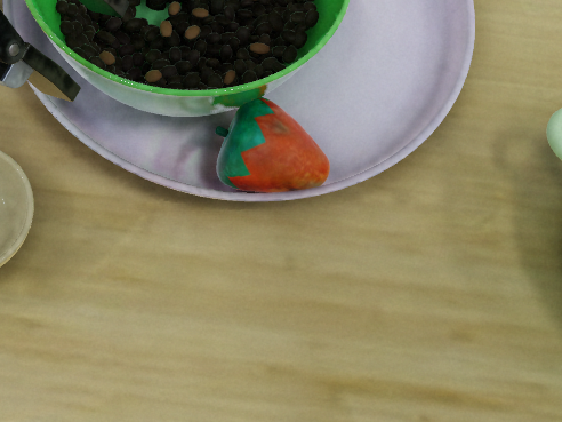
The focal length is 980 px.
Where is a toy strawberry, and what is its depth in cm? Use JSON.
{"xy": [258, 124], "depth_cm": 43.6}
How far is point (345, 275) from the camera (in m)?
0.451
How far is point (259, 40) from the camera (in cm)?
48.9
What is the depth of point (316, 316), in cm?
44.0
